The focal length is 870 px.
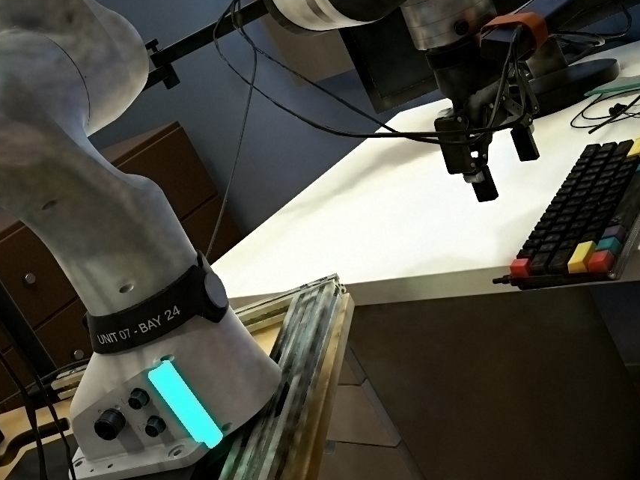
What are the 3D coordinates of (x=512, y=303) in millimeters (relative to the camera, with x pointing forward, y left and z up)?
(1446, -317, -105)

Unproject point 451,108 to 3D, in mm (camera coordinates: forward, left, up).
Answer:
(1605, -242, 241)

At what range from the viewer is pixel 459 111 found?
2.895 feet

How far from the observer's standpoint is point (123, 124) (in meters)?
2.55

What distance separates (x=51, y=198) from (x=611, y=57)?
109.9 centimetres

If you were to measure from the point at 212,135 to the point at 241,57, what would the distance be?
0.29m

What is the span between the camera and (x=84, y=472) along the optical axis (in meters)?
0.82

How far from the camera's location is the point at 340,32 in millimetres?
1413

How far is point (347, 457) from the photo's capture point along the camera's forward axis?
1301 millimetres

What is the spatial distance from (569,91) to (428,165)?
0.806ft

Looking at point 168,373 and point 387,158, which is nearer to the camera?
point 168,373

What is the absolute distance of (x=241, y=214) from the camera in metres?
2.45

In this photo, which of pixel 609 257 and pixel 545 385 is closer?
pixel 609 257

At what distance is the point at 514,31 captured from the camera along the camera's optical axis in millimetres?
780

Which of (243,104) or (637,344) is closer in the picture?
(637,344)

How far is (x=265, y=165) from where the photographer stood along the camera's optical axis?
2276 millimetres

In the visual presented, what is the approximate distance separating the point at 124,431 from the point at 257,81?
144.6cm

